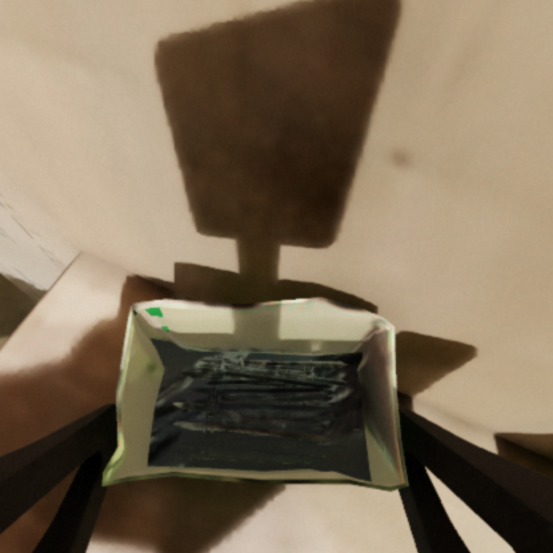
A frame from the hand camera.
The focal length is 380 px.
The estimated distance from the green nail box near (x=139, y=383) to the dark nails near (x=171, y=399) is 2.0 centimetres.
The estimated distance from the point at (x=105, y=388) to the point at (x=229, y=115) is 14.1 centimetres.
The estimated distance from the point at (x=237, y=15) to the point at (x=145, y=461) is 12.3 centimetres.
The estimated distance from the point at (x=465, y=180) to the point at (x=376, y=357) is 6.1 centimetres.
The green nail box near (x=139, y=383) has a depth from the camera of 11.2 centimetres.
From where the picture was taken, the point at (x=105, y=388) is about 17.0 centimetres away.
